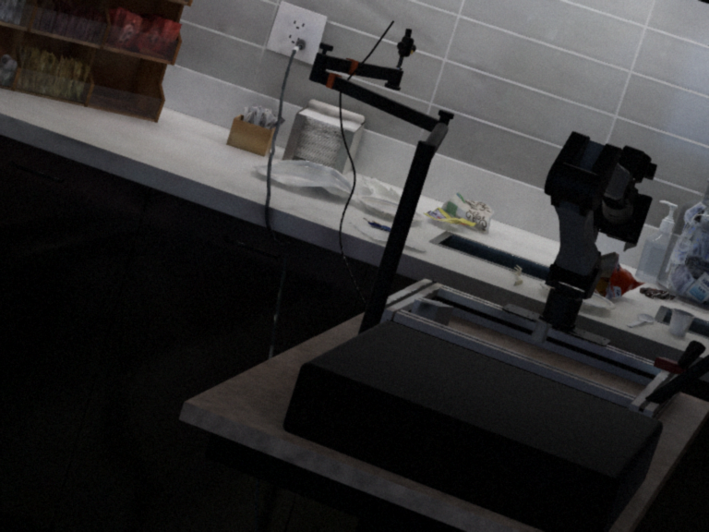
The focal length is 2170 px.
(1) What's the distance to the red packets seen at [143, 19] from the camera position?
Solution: 15.2 ft
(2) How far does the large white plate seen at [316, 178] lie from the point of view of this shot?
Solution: 15.0 ft
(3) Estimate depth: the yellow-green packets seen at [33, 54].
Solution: 15.1 ft
